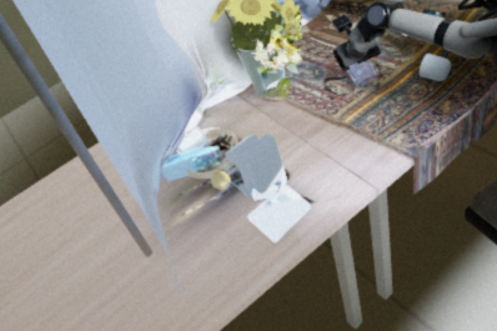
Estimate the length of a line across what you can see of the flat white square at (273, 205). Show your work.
Real size ≈ 13.8 cm
Opposite edges: (254, 225), (291, 188)
Size in the image = √((291 - 254)² + (225 - 188)²) = 52 px
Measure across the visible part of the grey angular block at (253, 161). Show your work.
Real size ≈ 14.6 cm
Opposite edges: (243, 139), (266, 191)
Size in the image = √((266 - 243)² + (191 - 139)²) = 57 px
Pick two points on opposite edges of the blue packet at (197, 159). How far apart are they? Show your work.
Real size ≈ 17.8 cm
Opposite edges: (162, 172), (220, 151)
Size in the image = √((220 - 162)² + (172 - 151)²) = 62 px
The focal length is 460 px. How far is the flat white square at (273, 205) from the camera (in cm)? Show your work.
Depth = focal length × real size / size in the image = 460 × 13.8 / 52 = 122.1 cm
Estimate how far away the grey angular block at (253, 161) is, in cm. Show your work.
Depth = focal length × real size / size in the image = 460 × 14.6 / 57 = 117.8 cm
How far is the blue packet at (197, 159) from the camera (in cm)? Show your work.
Depth = focal length × real size / size in the image = 460 × 17.8 / 62 = 132.1 cm
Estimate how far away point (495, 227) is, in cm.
163.5
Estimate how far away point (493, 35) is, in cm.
94.5
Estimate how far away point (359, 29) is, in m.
1.20
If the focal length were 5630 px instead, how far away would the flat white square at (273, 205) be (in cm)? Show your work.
Depth = focal length × real size / size in the image = 5630 × 13.8 / 52 = 1494.1 cm
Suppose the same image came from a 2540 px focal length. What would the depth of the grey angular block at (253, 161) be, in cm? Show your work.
Depth = focal length × real size / size in the image = 2540 × 14.6 / 57 = 650.6 cm
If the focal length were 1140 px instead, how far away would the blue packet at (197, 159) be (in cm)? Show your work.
Depth = focal length × real size / size in the image = 1140 × 17.8 / 62 = 327.3 cm
